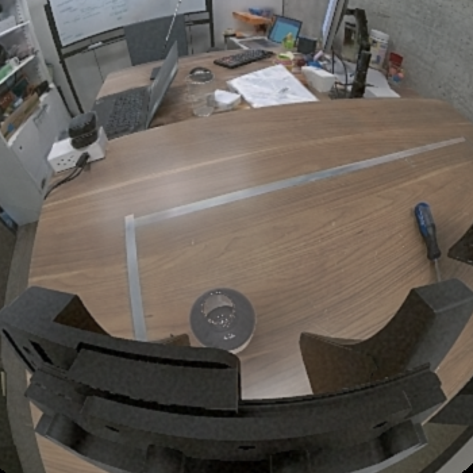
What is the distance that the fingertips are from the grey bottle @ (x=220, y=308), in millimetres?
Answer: 155mm.
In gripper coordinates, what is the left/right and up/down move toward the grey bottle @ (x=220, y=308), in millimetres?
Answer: 27mm left, then 89mm down.
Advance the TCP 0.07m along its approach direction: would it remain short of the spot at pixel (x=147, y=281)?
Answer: Yes.
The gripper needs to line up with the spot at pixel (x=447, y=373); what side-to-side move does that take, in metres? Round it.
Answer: 0.31m right.
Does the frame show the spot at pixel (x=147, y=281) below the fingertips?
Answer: No.
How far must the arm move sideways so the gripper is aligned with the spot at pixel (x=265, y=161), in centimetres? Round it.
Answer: 5cm right.
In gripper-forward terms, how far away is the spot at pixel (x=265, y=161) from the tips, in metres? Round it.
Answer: 0.36m.
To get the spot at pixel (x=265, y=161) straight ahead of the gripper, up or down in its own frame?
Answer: Up.
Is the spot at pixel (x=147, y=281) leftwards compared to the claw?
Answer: Yes.
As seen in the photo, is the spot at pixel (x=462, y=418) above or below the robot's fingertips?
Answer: Below.
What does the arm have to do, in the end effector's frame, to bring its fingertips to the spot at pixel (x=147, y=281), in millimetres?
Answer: 134mm left, then 80mm down, then 161mm forward.
